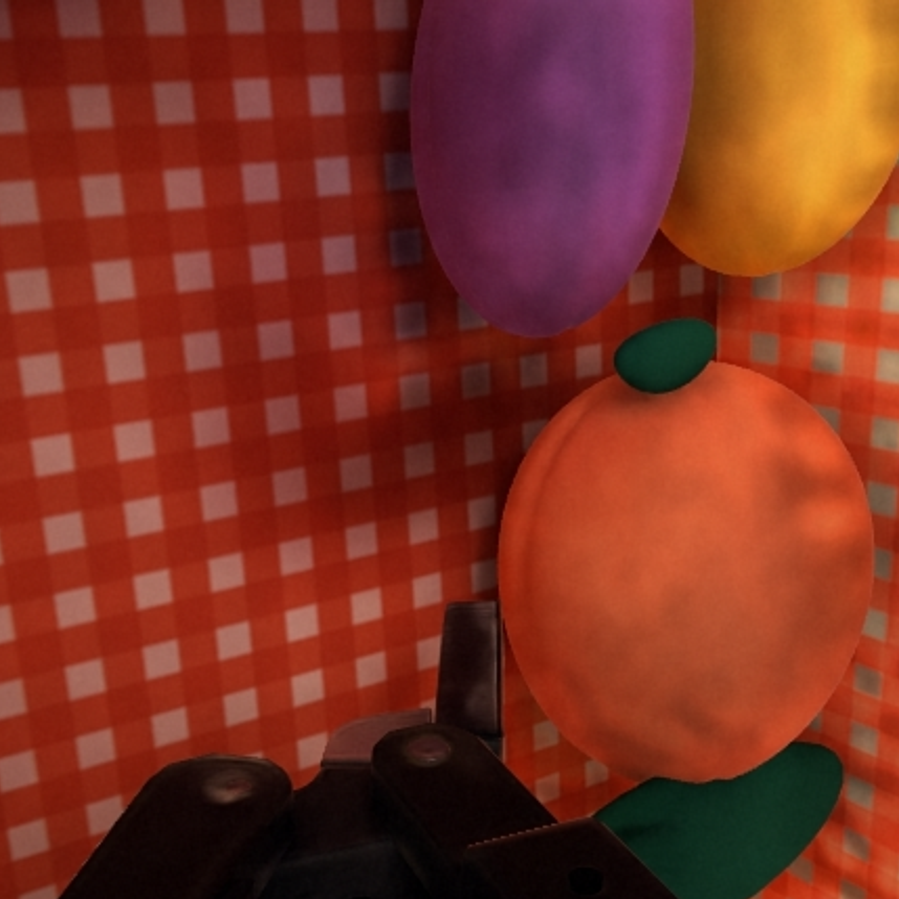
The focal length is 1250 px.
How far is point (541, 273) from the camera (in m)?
0.149
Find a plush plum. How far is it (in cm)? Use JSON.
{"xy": [583, 166], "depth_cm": 13.9}
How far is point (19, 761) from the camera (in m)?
0.172
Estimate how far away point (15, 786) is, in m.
0.173
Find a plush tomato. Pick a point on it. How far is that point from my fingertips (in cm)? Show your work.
Where the fingertips would meet: at (720, 652), depth: about 17.1 cm
Plush tomato: at (705, 600), depth: about 16.6 cm
Ahead = object depth - fingertip depth = 16.6 - 17.1 = -0.5 cm
Right of the fingertips: about -0.3 cm
Down from the fingertips: about -0.8 cm
Total distance = sqrt(ahead^2 + right^2 + down^2) = sqrt((-0.5)^2 + (-0.3)^2 + (-0.8)^2) = 1.0 cm
